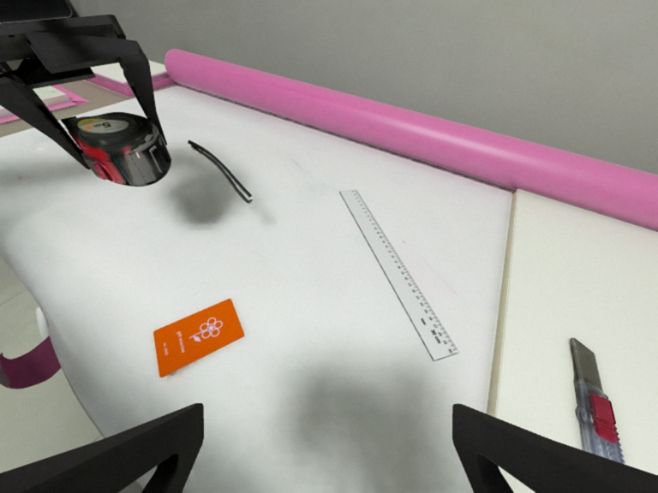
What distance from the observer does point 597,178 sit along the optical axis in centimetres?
40.2

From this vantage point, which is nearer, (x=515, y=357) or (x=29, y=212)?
(x=515, y=357)

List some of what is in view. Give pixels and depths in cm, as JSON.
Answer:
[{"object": "clear ruler", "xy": [429, 333], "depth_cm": 28.6}, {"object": "orange card", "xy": [212, 335], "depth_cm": 27.0}, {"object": "pink roll", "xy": [345, 118], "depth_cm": 53.8}]

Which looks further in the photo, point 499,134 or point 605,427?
point 499,134

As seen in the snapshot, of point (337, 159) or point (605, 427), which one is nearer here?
point (605, 427)

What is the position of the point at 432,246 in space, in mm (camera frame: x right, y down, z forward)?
(161, 1, 378)

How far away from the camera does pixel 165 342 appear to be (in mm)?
262

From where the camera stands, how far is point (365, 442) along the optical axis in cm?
22.0

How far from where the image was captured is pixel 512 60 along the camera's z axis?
589 millimetres

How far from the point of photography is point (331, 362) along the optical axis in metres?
0.261

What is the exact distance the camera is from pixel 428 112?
2.466 feet

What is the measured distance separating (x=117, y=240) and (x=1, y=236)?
0.593ft

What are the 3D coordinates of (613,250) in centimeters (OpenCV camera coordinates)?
(43.6, 0.6, 37.0)

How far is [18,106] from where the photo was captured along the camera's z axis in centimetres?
18.9

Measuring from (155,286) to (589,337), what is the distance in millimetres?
523

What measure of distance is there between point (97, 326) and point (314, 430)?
278mm

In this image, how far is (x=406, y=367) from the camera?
0.262 meters

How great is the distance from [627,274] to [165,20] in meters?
1.652
